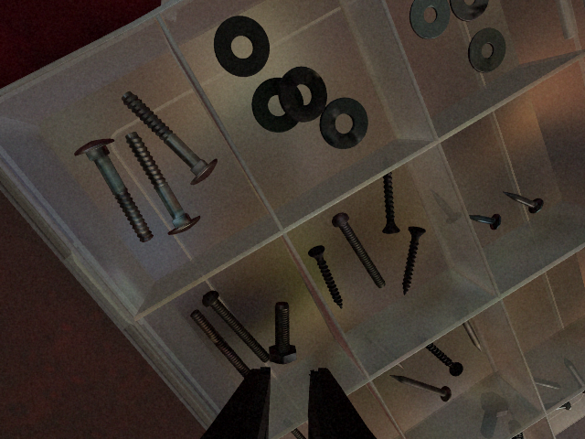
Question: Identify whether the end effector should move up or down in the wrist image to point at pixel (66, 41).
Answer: Up.

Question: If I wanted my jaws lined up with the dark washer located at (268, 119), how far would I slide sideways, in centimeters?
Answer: Left 0.7 centimetres.

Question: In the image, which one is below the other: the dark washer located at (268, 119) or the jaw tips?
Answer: The jaw tips.

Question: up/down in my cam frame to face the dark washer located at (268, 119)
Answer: Up.

